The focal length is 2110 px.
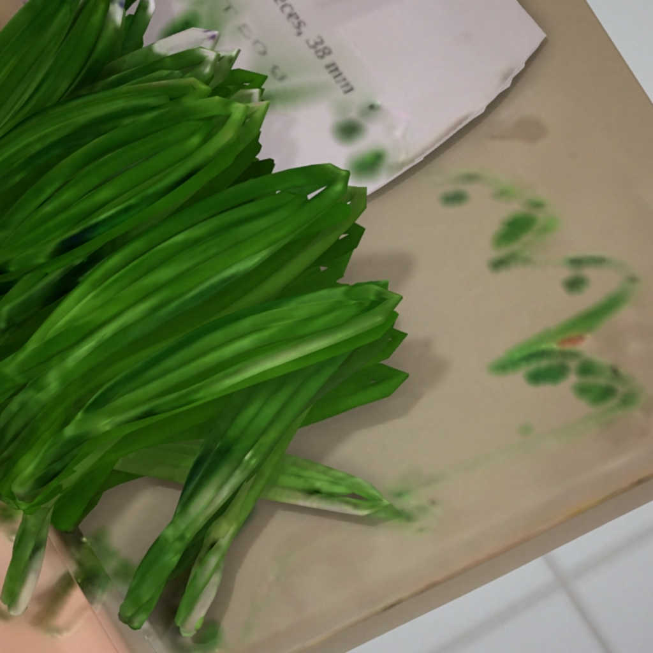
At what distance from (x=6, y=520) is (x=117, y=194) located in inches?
5.62

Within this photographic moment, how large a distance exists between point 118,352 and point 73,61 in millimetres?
114

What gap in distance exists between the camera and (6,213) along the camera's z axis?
73.8 cm

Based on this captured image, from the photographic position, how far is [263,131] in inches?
33.17

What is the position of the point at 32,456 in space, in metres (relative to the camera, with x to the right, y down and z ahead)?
(-0.102, 0.045, 0.732)

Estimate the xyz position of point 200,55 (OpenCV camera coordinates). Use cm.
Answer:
(-4.6, -9.8, 76.6)

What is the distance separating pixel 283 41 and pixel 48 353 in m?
0.194

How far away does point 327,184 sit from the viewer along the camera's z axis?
739 millimetres

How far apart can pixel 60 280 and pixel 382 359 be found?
0.399 feet

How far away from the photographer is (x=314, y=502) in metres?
0.783

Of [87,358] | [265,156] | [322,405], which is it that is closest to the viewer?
[87,358]

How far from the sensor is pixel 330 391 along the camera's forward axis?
0.786 m

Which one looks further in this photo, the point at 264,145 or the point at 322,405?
the point at 264,145

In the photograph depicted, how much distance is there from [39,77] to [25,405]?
0.432 ft

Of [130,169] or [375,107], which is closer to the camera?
[130,169]

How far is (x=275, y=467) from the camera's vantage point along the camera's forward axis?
2.548ft

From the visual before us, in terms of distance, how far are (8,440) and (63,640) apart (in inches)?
3.74

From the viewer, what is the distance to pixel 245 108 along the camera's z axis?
0.727 m

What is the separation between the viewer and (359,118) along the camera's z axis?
0.850m

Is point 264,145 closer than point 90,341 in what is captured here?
No

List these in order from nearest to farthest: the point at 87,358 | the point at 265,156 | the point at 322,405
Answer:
the point at 87,358 → the point at 322,405 → the point at 265,156

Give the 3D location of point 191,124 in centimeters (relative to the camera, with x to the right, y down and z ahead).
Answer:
(-4.6, -6.9, 72.7)

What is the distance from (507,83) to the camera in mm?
867
